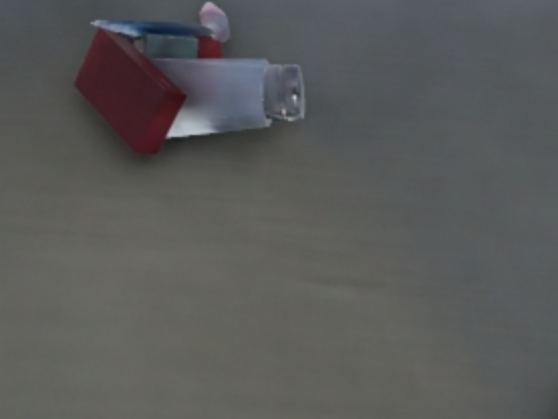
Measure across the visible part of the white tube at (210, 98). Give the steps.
Physical size ≈ 4.1 cm
Opposite edges: (209, 58), (212, 132)
Size in pixels = √((212 − 209)² + (132 − 58)²) = 74 px
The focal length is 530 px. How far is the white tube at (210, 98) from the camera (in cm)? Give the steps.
Distance from the camera = focal length × physical size ÷ size in pixels = 530 × 4.1 ÷ 74 = 29.4 cm
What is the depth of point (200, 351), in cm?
23.3
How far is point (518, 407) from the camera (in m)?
0.219
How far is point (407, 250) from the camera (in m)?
0.262
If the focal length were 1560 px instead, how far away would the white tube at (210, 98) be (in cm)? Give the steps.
Distance from the camera = focal length × physical size ÷ size in pixels = 1560 × 4.1 ÷ 74 = 86.4 cm
